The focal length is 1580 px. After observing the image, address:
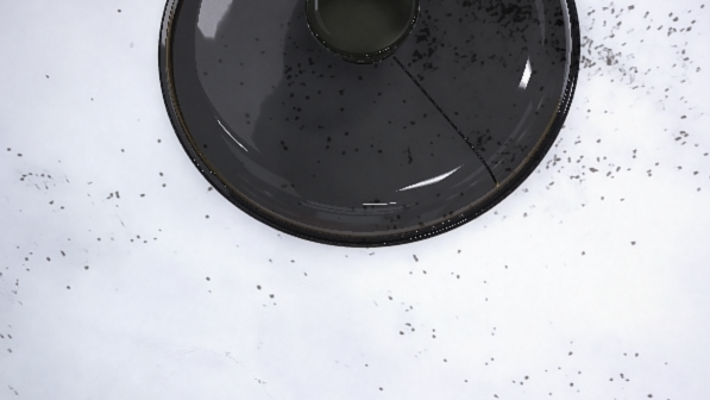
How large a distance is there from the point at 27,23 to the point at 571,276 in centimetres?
18.0

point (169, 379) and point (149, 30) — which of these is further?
point (149, 30)

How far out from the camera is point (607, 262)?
1.455 feet

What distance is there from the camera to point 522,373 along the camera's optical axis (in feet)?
1.43

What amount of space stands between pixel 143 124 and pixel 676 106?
15.6 cm

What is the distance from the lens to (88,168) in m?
0.46

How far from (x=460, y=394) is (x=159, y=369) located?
0.278 feet

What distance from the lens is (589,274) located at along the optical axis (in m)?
0.44

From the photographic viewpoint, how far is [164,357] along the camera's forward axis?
0.44 m

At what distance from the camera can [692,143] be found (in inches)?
17.81

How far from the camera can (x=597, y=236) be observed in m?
0.45

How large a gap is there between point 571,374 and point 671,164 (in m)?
0.07

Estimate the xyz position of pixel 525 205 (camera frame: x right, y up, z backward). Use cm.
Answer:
(4.9, -0.2, -45.0)

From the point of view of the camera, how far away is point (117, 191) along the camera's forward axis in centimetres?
46.0

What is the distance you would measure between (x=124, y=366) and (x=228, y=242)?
0.05m

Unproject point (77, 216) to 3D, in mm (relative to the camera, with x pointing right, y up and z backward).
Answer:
(-81, -5, -458)

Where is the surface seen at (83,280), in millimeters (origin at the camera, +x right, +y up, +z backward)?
(-78, -23, -452)

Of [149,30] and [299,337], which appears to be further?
[149,30]

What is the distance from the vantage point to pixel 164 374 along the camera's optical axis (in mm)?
442

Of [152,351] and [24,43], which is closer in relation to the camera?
[152,351]

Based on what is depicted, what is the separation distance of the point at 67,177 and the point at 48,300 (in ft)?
0.12
